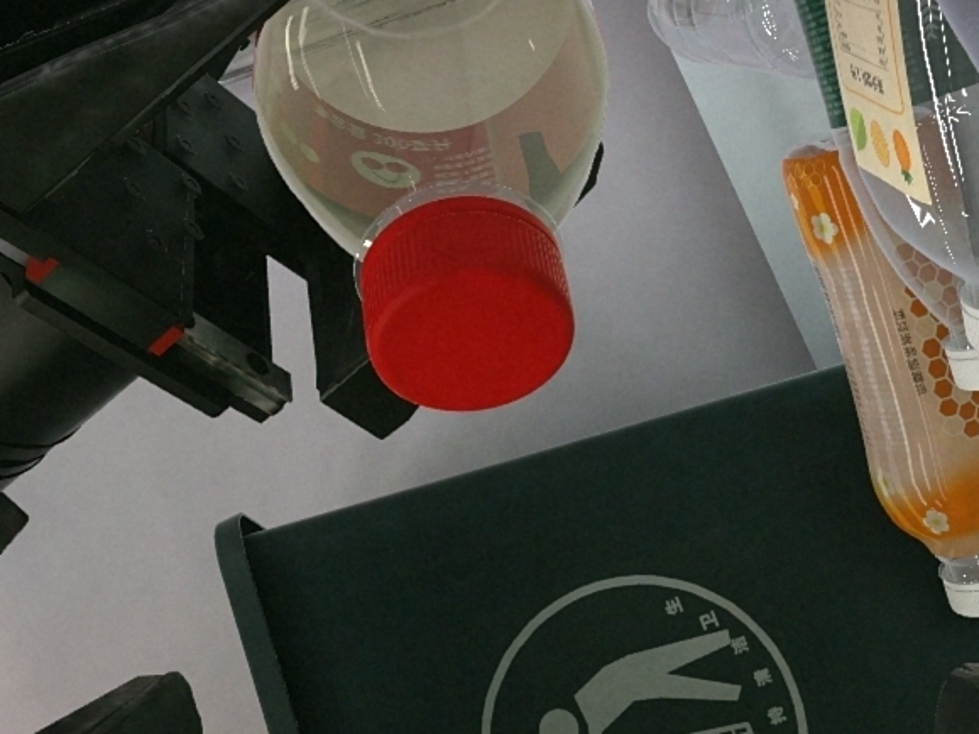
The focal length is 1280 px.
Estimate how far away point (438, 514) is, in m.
0.585
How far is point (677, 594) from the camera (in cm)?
57.9
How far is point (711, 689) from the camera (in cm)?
56.7
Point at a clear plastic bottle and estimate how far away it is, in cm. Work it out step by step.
Position in the image: (393, 38)
Edge pixels: (264, 140), (608, 80)
Size in pixels = √((608 − 264)² + (140 − 80)²) = 349 px
Physical size ≈ 5.8 cm
Distance = focal length × physical size / size in pixels = 1280 × 5.8 / 349 = 21.3 cm
